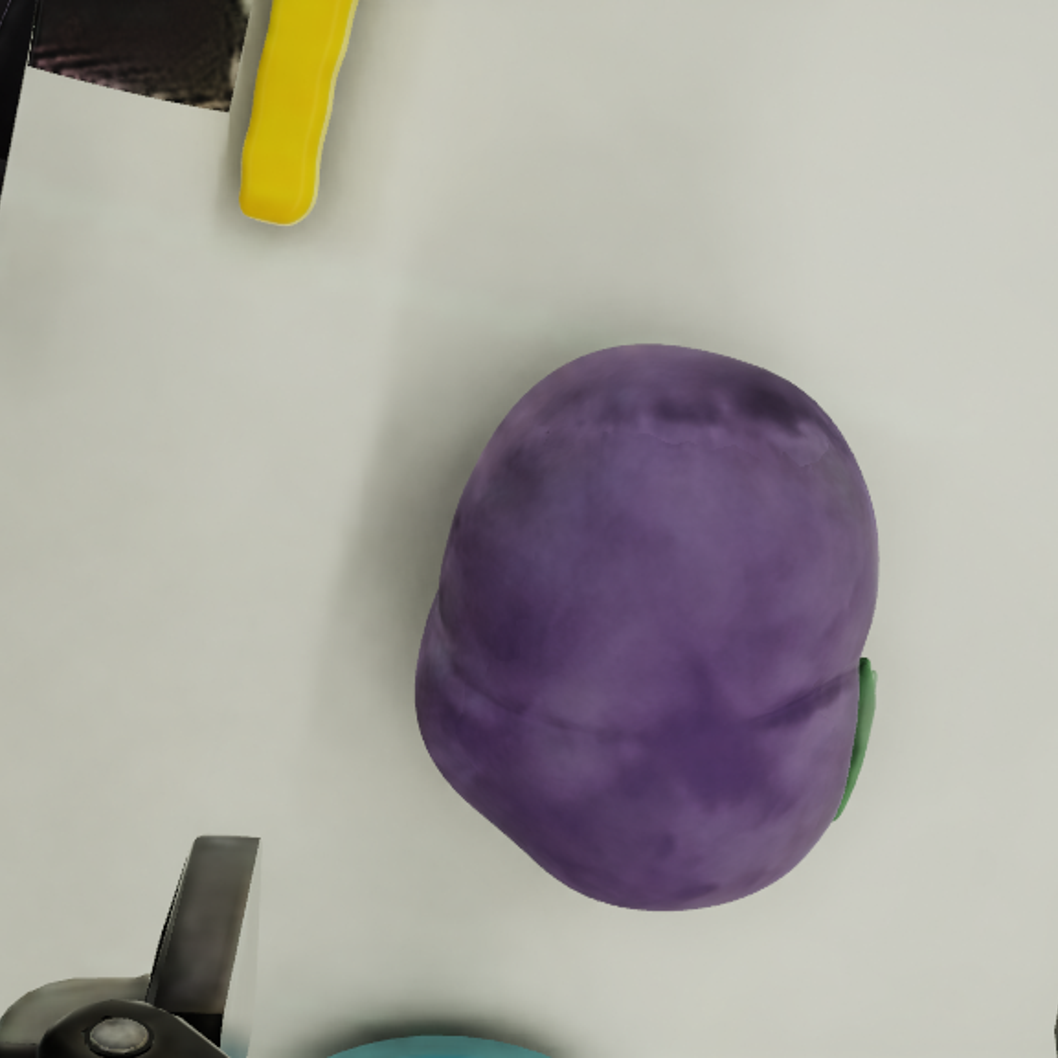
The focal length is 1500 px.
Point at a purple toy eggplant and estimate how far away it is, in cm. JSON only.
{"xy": [640, 522], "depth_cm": 19.9}
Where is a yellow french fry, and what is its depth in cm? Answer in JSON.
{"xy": [287, 89], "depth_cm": 23.6}
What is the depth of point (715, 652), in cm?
20.0
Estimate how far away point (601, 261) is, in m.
0.25
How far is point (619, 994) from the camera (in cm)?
28.4
